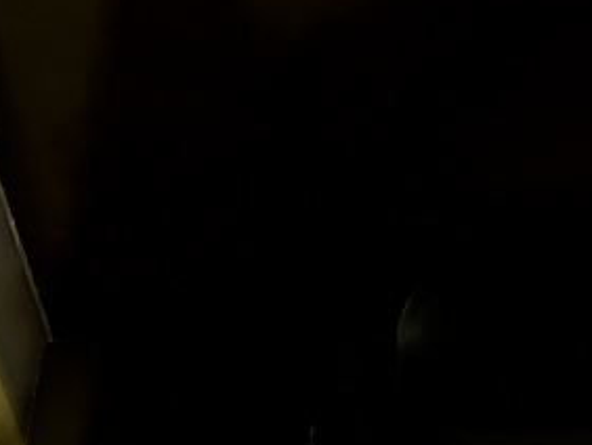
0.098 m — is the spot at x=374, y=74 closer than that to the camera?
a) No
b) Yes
a
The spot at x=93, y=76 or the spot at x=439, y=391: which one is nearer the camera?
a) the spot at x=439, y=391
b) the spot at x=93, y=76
a
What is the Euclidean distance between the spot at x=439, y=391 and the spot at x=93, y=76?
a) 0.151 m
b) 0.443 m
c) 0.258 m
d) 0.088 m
d
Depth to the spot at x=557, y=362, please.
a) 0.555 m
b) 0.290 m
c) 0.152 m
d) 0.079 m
c
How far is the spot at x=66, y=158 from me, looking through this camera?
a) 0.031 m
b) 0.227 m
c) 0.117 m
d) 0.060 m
b
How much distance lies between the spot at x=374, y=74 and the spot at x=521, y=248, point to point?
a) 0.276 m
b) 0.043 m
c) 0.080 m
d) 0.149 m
b
